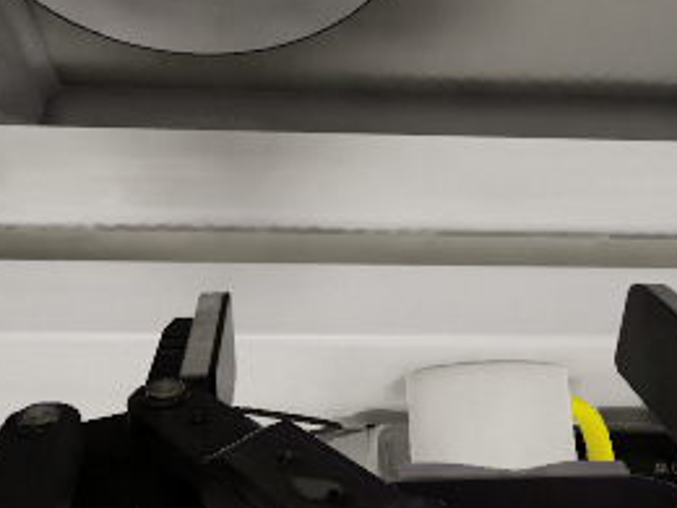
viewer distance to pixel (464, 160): 353 millimeters
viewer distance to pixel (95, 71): 436 millimeters
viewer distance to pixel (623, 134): 499 millimeters
